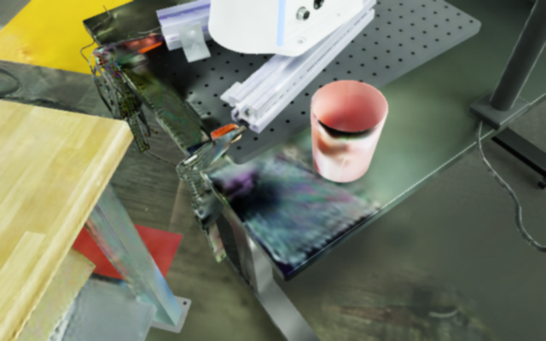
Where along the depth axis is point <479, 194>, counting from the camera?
1.44 m

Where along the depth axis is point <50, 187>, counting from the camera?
0.58 m

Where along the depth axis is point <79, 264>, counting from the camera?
1.03 m

